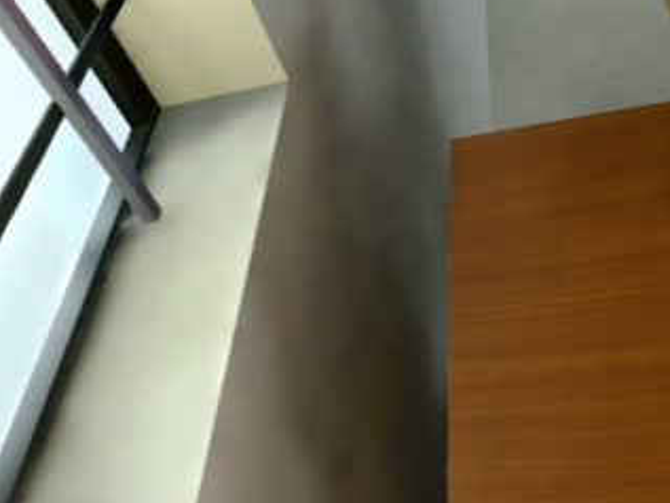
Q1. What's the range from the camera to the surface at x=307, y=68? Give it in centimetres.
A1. 66.2

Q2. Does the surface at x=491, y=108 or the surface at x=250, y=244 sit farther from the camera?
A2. surface at x=491, y=108

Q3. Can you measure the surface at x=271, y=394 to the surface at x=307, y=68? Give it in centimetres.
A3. 29.1

